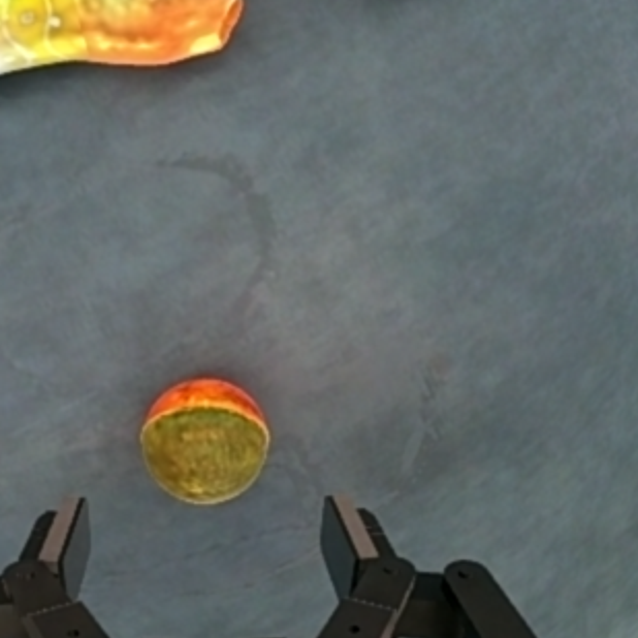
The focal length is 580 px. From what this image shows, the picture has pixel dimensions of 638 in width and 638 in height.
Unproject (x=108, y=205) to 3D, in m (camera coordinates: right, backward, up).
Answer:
(-0.083, -0.216, 0.044)

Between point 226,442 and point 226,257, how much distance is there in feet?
0.25

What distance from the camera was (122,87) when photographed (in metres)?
0.21

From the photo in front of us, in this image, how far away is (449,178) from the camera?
244 millimetres

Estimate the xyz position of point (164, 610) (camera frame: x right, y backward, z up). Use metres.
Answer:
(-0.070, -0.267, -0.151)

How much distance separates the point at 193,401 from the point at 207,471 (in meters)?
0.03

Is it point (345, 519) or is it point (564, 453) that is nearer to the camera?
point (345, 519)

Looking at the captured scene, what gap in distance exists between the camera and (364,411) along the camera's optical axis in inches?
10.25

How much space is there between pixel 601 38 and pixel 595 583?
1.040 feet

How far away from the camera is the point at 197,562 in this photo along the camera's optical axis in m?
0.26

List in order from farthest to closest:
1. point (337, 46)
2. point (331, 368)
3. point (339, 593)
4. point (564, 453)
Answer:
point (564, 453) > point (331, 368) > point (337, 46) > point (339, 593)

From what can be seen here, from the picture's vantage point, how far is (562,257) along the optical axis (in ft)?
0.87

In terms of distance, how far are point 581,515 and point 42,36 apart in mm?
353

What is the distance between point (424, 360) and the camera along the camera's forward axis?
26.1 cm

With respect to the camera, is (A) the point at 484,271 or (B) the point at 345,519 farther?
(A) the point at 484,271

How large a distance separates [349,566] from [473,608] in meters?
0.04

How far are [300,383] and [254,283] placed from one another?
48 millimetres

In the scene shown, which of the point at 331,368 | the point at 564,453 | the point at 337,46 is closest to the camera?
the point at 337,46

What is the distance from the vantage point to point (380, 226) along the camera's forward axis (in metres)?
0.24

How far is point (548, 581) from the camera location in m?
0.32

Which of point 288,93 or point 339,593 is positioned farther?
point 288,93

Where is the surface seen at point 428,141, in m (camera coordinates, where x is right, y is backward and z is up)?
(0.048, -0.238, 0.073)

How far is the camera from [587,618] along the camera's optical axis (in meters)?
0.34
